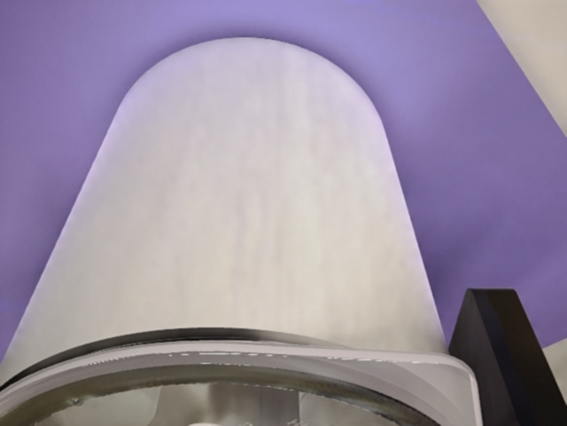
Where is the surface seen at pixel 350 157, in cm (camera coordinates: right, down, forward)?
(1.4, -1.1, 11.2)

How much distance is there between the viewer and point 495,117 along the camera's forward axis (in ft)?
0.531

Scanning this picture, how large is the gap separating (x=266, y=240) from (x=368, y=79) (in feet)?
0.283

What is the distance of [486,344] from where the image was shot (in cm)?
8.3

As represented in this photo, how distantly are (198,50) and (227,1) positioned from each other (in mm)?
14

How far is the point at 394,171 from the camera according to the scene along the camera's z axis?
0.440 ft

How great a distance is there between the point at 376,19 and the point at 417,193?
0.060 m

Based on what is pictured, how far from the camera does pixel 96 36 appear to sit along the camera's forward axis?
0.146 meters

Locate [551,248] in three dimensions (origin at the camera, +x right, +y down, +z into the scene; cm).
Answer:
(9.5, 1.3, 19.5)

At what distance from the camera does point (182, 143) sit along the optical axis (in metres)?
0.105

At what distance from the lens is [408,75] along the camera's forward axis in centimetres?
15.3

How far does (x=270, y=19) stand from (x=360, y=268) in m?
0.083

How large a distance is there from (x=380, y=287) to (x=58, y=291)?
0.050 m

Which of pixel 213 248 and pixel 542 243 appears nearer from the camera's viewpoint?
pixel 213 248

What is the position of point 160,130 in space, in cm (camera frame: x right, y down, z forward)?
(-2.5, -1.7, 11.2)

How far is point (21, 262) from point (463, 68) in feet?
0.526

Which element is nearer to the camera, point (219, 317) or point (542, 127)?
point (219, 317)

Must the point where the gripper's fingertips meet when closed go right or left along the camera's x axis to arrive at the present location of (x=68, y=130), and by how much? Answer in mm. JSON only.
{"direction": "left", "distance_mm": 51}

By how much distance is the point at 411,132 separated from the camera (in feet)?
0.541

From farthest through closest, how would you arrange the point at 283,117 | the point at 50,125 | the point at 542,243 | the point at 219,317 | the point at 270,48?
the point at 542,243 > the point at 50,125 > the point at 270,48 > the point at 283,117 > the point at 219,317

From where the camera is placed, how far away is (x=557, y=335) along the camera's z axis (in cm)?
22.5

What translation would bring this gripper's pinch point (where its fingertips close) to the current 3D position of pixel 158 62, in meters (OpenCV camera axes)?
(-0.022, -0.051, 0.042)

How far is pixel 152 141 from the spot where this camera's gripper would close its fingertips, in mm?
28

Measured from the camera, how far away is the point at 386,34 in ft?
0.478

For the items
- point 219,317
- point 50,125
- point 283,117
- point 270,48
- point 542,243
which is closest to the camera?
point 219,317

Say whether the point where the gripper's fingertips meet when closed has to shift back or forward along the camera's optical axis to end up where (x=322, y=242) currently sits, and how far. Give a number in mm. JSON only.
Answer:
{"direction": "back", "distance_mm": 22}

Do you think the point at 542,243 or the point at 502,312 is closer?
the point at 502,312
